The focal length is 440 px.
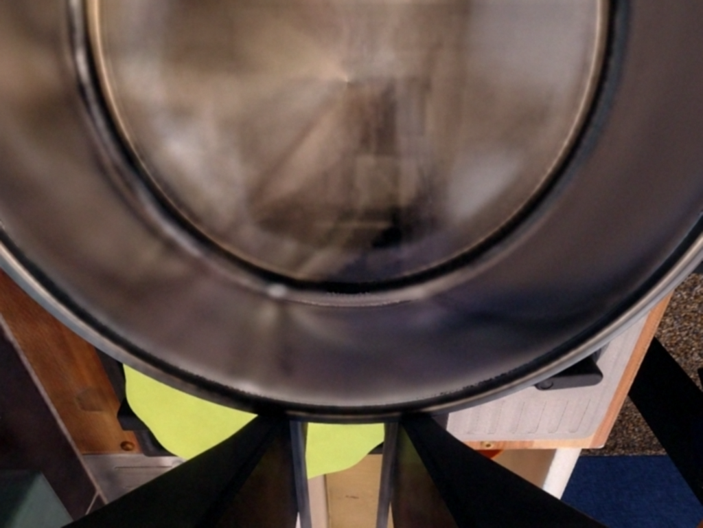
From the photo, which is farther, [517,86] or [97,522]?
[517,86]

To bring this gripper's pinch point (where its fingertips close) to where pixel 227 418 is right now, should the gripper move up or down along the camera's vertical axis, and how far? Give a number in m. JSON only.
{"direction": "down", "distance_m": 0.027}

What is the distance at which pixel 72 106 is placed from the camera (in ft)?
0.228

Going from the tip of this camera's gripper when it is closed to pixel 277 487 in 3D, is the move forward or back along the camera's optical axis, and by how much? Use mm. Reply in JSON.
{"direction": "back", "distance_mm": 35}

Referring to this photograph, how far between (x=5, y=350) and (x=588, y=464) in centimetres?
117.4

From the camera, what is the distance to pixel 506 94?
73 mm

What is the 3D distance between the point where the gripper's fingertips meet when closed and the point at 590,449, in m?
1.225

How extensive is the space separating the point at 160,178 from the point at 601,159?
0.252 ft

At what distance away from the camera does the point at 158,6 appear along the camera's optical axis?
0.067m

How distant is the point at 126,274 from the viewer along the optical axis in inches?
2.81

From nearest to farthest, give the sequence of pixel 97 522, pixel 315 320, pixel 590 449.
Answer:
pixel 97 522
pixel 315 320
pixel 590 449

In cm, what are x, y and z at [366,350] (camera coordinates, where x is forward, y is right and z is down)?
(8.2, 0.3, 1.6)

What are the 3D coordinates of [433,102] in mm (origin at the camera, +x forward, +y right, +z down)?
(75, 14, -27)

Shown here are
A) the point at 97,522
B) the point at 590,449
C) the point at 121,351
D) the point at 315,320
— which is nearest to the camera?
the point at 97,522

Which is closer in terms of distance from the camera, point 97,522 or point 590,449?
point 97,522

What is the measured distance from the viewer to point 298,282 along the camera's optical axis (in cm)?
9.2

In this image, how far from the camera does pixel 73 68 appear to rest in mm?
69

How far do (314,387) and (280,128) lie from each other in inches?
1.77

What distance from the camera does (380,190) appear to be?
83mm

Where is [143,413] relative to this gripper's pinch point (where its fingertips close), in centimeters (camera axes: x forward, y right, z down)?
(5.5, -7.2, 2.2)

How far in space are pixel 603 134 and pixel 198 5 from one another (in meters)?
0.068

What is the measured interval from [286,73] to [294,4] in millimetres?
10

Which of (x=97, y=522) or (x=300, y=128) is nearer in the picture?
(x=97, y=522)

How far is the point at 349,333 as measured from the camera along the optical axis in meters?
0.086

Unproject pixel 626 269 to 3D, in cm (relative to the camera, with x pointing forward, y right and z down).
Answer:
(6.2, 3.9, 0.1)

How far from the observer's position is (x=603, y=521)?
92.0 centimetres

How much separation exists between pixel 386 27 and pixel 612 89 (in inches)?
1.47
